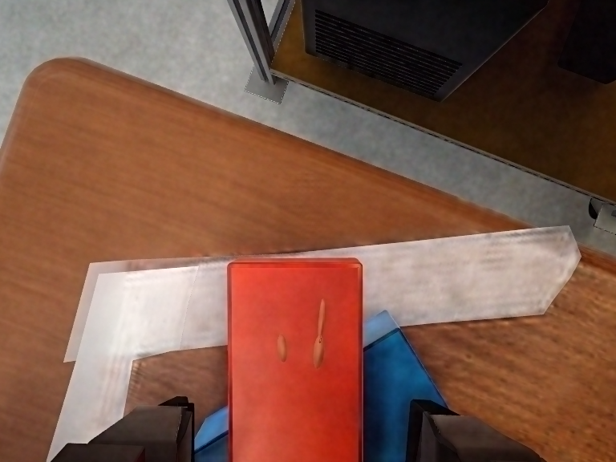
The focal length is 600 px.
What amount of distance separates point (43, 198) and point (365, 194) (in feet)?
0.294

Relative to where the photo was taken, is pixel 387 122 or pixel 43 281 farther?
pixel 387 122

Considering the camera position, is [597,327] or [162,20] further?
[162,20]

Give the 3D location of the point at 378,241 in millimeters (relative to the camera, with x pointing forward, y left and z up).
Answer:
(165, -20, -3)

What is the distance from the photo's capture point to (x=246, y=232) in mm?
165

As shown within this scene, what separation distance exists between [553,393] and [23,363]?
0.148m

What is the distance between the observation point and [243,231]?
0.165m

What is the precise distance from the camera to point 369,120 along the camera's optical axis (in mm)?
820

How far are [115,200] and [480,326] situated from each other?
107 mm

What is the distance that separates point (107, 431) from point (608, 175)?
0.660 meters

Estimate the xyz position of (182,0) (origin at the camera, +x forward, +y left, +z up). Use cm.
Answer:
(82.0, 17.3, 31.8)

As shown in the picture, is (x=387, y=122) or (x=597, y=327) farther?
(x=387, y=122)

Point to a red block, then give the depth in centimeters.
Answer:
[308, 337], 12.4 centimeters

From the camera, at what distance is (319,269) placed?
123 mm

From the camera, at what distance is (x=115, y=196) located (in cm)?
16.6

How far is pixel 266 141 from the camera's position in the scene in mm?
166

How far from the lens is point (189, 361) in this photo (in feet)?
0.546

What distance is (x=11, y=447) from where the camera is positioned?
0.168 meters
